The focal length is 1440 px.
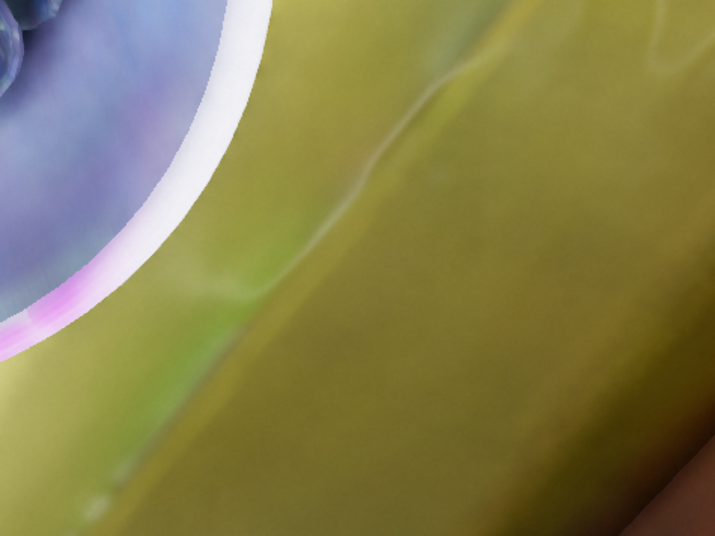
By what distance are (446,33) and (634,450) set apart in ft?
0.254

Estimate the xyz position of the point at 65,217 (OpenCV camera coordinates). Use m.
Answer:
(-0.036, -0.006, 0.173)

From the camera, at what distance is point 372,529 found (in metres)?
0.243

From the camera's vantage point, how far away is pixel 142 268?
219 millimetres

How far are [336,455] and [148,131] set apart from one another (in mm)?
85

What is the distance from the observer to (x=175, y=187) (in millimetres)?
164

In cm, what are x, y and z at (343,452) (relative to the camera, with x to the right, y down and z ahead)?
(-0.2, 3.0, 23.6)

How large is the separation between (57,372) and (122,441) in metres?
0.016

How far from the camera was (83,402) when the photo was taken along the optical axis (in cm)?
22.8

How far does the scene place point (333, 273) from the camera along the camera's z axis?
22.2cm

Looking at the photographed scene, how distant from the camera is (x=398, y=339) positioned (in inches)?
8.97

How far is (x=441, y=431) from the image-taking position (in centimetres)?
23.6

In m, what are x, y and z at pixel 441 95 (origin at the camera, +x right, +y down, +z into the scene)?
(0.012, -0.025, 0.211)

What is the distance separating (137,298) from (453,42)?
0.203ft

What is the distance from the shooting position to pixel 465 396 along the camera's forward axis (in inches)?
9.18

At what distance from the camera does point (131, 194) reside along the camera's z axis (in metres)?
0.168
